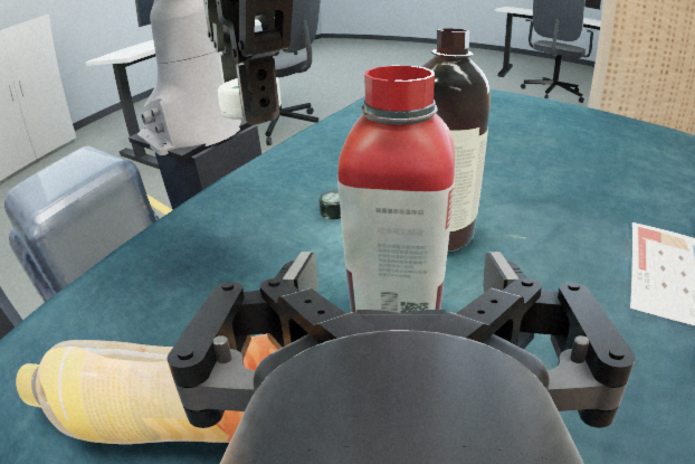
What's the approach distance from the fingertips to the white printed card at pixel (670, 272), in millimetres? 103
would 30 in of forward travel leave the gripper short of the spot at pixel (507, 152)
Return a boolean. false
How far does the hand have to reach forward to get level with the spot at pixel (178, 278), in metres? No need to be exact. 0.10
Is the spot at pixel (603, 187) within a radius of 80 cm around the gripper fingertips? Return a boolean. true
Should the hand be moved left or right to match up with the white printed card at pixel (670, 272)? right
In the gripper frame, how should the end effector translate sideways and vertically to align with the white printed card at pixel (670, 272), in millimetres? right 266, down 61
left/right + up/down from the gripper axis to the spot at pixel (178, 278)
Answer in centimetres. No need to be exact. left 20, down 6
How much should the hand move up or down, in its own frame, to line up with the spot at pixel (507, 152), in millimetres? up 27
